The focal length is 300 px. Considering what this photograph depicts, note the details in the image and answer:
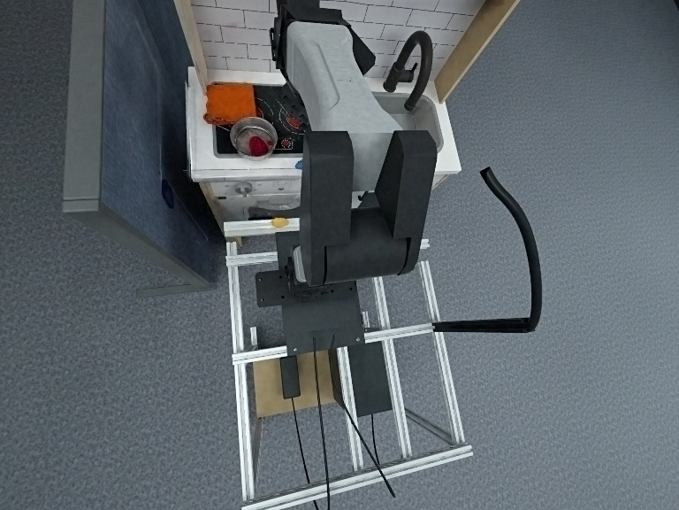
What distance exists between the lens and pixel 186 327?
45.44 inches

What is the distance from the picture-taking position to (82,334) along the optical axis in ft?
3.54

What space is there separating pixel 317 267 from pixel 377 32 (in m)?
0.69

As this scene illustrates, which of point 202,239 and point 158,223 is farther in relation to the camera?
point 202,239

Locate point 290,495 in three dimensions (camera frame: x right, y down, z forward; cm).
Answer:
(-8.8, 43.2, 54.7)

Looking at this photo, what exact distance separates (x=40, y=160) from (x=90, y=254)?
17.02 inches

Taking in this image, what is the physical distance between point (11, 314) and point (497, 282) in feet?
6.42

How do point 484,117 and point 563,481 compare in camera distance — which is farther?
point 484,117

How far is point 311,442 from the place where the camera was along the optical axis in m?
1.15

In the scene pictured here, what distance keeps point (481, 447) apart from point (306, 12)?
1.57 metres

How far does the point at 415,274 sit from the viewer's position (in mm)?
1406

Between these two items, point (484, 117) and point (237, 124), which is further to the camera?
point (484, 117)

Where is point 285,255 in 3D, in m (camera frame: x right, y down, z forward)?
(-0.114, 0.001, 0.634)

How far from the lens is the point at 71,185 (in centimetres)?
41.7

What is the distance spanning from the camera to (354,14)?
636mm

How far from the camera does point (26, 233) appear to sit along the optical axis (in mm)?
1116

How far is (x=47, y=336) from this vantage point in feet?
3.46
